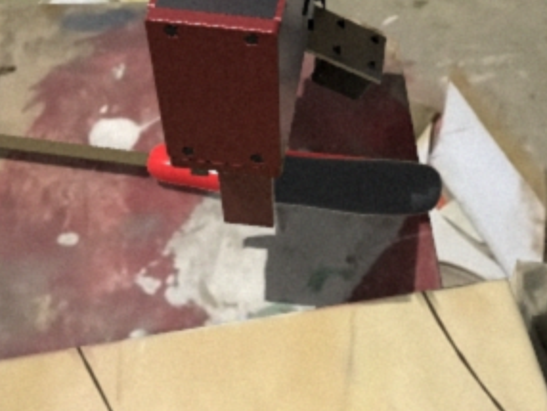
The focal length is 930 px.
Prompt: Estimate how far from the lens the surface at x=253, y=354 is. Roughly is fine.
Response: 16 inches, roughly.

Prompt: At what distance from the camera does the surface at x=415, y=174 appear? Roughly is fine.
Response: 18 inches from the camera.

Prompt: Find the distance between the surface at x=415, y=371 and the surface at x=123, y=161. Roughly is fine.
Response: Close to 7 inches.

